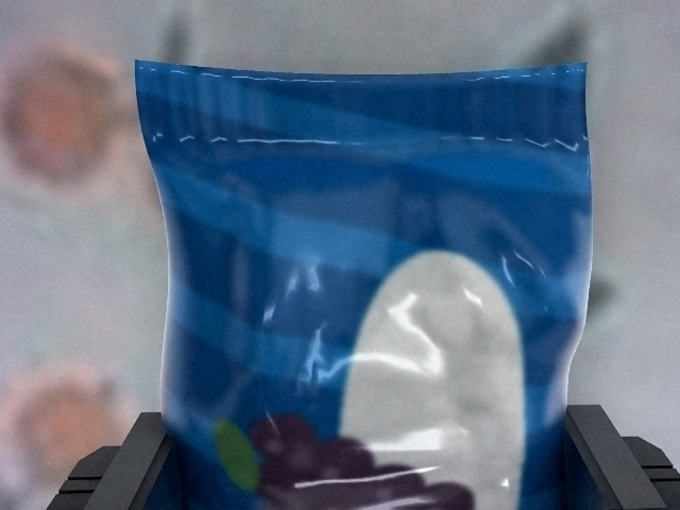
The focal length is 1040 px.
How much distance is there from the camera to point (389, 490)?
12.7 cm

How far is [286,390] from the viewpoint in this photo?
127 mm

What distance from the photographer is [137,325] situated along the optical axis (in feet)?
0.66

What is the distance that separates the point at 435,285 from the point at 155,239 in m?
0.08

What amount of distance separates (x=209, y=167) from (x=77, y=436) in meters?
0.09

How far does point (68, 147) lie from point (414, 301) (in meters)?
0.09

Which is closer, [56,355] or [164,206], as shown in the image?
[164,206]

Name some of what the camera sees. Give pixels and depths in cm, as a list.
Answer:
- blue small snack packet [311, 401]: 12.6 cm

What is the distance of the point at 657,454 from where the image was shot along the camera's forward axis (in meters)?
0.14

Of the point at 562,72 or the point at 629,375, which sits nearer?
the point at 562,72

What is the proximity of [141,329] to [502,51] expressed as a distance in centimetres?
8.6

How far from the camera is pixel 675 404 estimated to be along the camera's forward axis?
0.20 m

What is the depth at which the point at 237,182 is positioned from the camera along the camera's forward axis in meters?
0.14

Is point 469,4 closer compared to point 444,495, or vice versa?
point 444,495

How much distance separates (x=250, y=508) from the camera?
13.1cm

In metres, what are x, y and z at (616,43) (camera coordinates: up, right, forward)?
(0.039, 0.050, 0.186)

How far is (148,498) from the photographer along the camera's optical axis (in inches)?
4.75

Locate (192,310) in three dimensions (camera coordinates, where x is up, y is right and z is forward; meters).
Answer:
(-0.007, -0.019, 0.134)
